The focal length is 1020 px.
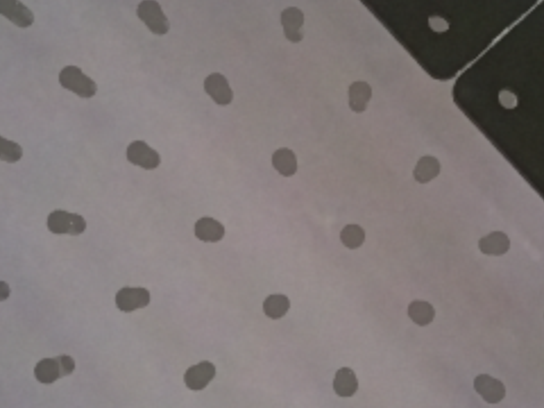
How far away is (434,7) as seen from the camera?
0.797ft

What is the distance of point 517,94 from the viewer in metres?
0.242

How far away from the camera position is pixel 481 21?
24.2 centimetres

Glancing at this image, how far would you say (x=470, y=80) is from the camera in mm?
241
